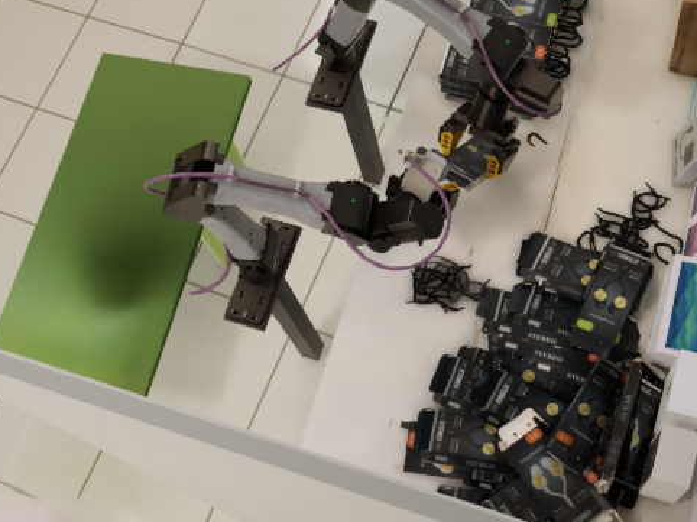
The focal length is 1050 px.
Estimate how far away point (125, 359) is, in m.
2.101
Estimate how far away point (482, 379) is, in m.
1.729
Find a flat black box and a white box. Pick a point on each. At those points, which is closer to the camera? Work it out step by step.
Flat black box: pixel (449, 376), depth ~ 174.9 cm
White box: pixel (663, 467), depth ~ 153.3 cm
Compare the depths: 153.3 < 174.9
Answer: white box
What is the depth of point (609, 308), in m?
1.752
